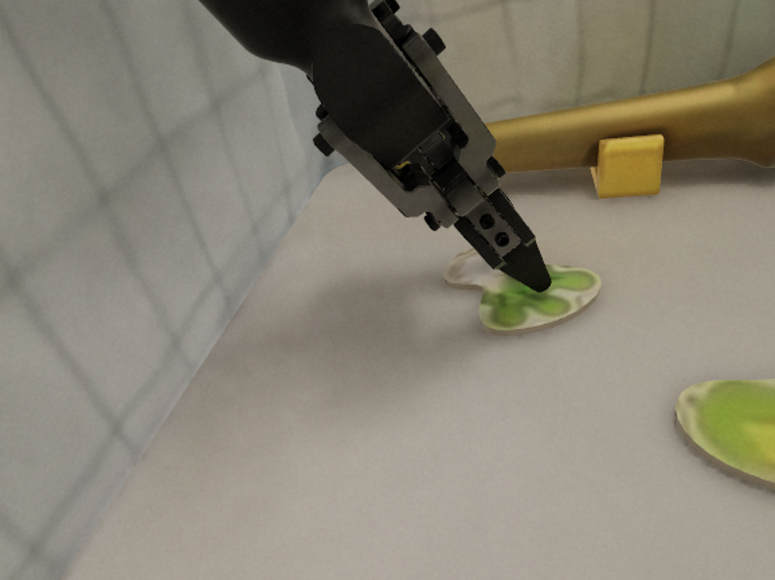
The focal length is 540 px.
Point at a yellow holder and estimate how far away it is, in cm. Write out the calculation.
Location: (618, 171)
Edge pixels: (625, 136), (630, 195)
Size in the image = sqrt((630 - 625)**2 + (195 - 136)**2) = 59 px
True size ~ 3.2 cm
Depth = focal length * true size / size in the image = 540 * 3.2 / 59 = 29.3 cm
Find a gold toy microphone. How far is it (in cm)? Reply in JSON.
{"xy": [766, 132], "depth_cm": 27.4}
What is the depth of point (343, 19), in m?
0.145
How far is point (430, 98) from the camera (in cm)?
15.1
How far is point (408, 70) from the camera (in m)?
0.140
